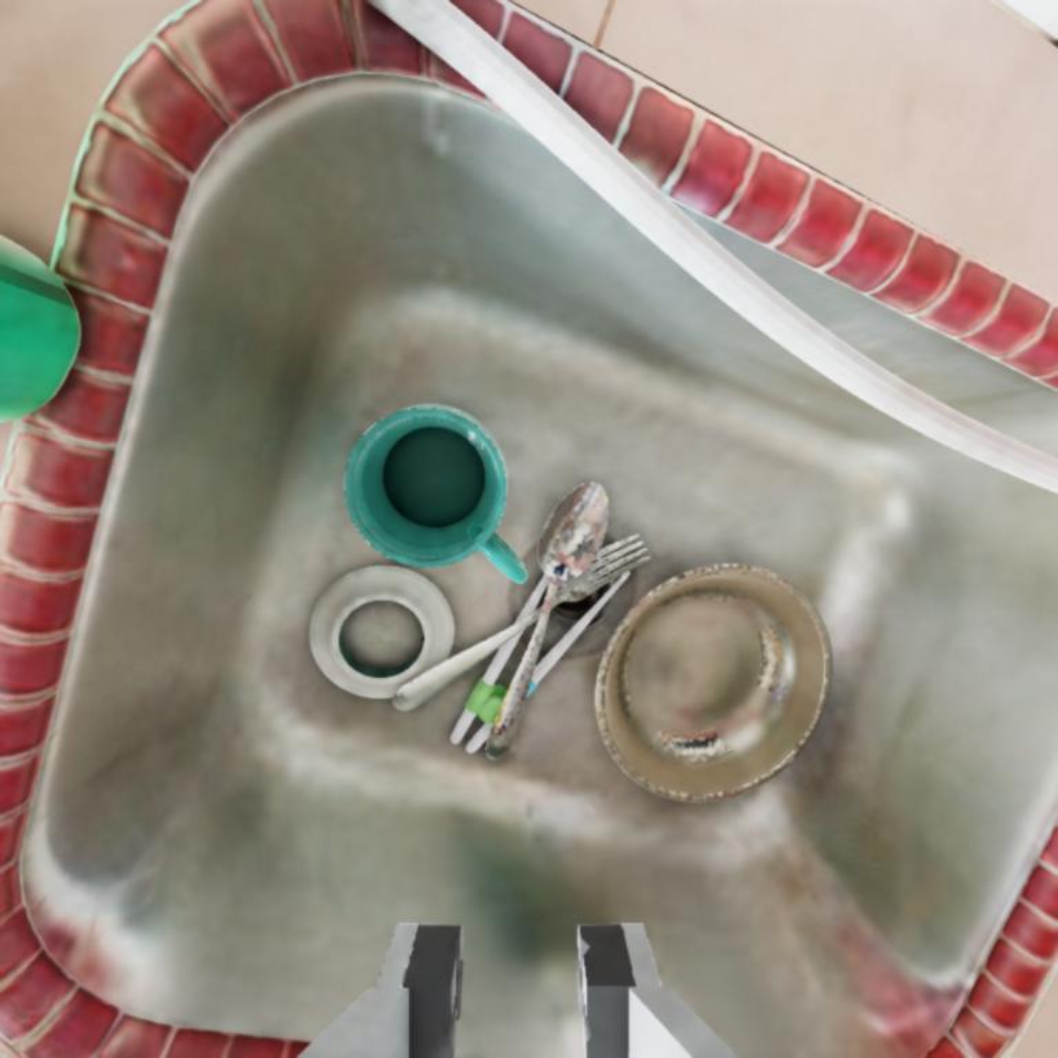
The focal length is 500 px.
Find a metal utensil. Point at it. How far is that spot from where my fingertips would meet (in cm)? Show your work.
Where the fingertips would meet: at (520, 946), depth ≈ 11.4 cm
Metal utensil: at (453, 667), depth ≈ 31.4 cm
Forward = object depth - fingertip depth = 31.4 - 11.4 = 20.0 cm
Right of the fingertips ≈ -4.6 cm
Down from the fingertips ≈ -0.9 cm
Distance = √(forward² + right² + down²) = √(20.0² + (-4.6)² + (-0.9)²) = 20.5 cm
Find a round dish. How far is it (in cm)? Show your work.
Position in the image: (756, 644)
Edge pixels: (624, 773), (804, 593)
Size in pixels = √((804 - 624)² + (773 - 593)²) = 255 px
Physical size ≈ 16.2 cm
Depth = focal length × physical size / size in pixels = 500 × 16.2 / 255 = 31.8 cm
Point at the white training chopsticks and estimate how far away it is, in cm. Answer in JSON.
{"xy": [477, 703], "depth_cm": 31.8}
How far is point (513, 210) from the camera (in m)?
0.20
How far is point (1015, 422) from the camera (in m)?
0.23
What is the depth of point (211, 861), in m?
0.23
